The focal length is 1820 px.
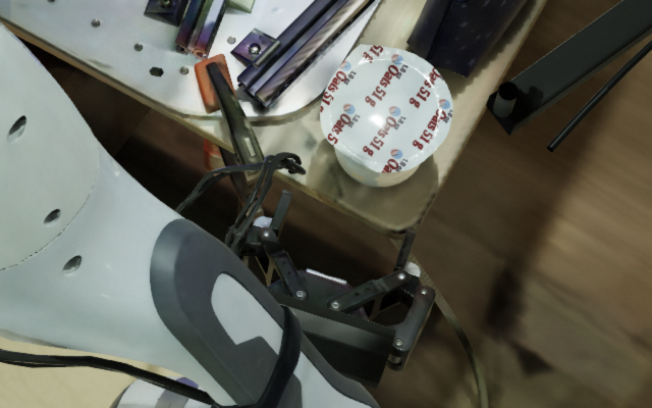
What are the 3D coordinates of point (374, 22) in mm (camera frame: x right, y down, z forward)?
(39, -146, 1468)

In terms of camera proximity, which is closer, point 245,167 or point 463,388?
point 245,167

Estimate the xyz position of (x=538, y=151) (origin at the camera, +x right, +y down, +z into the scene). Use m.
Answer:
(0.259, -0.064, 2.224)

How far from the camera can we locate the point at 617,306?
85.65 inches

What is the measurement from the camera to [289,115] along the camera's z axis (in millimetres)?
1441

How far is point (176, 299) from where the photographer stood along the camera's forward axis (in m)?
0.908

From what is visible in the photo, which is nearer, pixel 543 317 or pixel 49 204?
pixel 49 204

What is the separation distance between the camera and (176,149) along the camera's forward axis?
2218 mm

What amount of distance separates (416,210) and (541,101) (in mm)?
483

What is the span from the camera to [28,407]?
53.81 inches

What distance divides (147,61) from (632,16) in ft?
1.867

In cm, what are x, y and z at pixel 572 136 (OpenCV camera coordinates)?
(30.1, -8.3, 223.0)

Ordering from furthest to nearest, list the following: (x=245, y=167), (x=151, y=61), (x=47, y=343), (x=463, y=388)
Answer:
1. (x=463, y=388)
2. (x=151, y=61)
3. (x=245, y=167)
4. (x=47, y=343)

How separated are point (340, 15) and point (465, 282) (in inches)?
31.50

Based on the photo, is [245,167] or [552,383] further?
[552,383]

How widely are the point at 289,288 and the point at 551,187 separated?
1.009 m

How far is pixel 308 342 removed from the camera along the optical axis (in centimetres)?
100.3

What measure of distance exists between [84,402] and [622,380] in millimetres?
950

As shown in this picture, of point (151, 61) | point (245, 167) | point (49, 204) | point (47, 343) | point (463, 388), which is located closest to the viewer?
point (49, 204)

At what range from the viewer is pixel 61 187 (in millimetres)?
865

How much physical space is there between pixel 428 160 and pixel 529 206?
785 millimetres

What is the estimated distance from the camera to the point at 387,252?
2.189m

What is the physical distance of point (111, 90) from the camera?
2.013 meters
